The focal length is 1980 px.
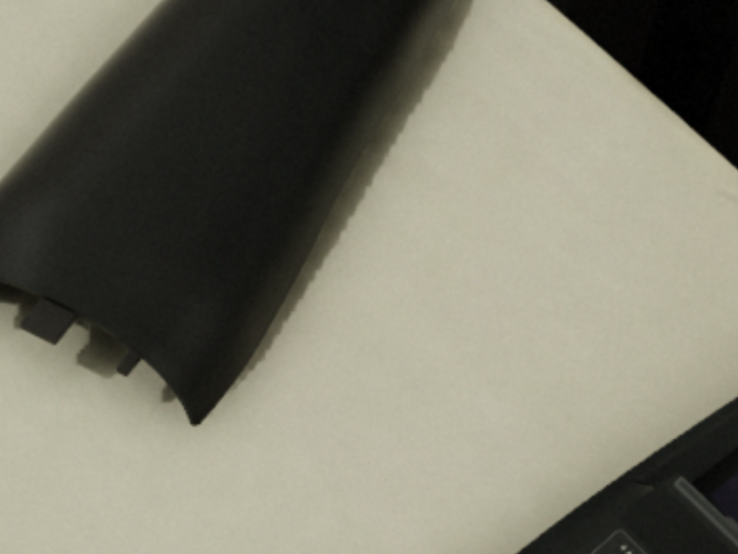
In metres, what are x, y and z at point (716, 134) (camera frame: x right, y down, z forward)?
(0.157, -0.064, 0.905)

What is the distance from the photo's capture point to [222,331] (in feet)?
0.88

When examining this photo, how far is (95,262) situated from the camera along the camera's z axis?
266 mm

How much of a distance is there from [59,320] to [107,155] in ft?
0.09

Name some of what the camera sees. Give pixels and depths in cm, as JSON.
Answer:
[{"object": "black battery cover", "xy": [118, 231], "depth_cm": 26.8}]

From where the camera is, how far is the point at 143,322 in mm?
264

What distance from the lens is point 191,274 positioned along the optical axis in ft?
0.88

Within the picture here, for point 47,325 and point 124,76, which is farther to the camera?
point 124,76

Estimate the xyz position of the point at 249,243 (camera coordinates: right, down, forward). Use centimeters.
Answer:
(-1.6, -0.5, 27.3)

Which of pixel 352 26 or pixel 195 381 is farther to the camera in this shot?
pixel 352 26

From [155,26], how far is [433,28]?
0.151 feet

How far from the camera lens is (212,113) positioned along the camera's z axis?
27.8 centimetres

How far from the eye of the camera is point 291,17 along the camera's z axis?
0.943 ft

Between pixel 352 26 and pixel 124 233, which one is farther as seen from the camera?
pixel 352 26

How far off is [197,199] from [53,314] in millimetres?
26

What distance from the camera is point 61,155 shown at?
0.28m

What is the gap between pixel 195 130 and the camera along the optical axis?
0.909ft
